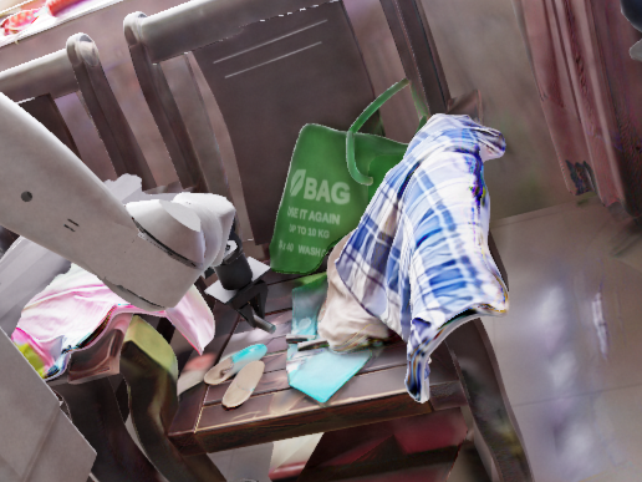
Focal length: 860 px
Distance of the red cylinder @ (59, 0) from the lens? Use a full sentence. From the lens, the red cylinder @ (59, 0) is about 2.02 metres away.
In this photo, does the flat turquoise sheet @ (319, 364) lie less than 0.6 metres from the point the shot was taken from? no
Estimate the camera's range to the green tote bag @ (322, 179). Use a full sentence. In this image, the depth of the green tote bag @ (322, 179) is roughly 1.75 metres.
